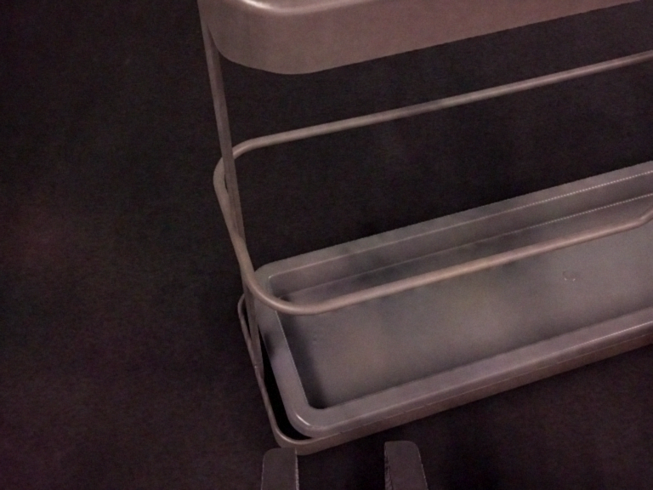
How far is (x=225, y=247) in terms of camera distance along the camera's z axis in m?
0.282

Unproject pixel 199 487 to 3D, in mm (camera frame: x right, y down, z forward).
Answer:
(-40, 76, 222)

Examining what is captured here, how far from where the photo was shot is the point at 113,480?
224mm

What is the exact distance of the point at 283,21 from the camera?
0.107 metres

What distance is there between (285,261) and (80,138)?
0.428ft

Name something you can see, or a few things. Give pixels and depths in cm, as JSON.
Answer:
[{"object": "utensil holder", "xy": [255, 31], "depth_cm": 10.9}]

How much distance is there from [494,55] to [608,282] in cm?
14.5

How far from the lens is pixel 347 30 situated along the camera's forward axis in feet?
0.365

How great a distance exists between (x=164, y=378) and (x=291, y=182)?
102mm

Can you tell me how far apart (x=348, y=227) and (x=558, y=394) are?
10.2cm

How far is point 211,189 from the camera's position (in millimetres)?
302

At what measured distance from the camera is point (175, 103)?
13.28 inches

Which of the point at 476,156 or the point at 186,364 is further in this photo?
the point at 476,156

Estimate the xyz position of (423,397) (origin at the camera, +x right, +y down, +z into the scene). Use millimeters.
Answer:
(30, 48, 222)

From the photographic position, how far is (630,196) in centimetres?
28.7

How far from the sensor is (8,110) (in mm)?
336

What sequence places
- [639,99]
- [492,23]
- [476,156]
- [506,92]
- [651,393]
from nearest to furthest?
[492,23] → [506,92] → [651,393] → [476,156] → [639,99]

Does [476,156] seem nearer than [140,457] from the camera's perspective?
No
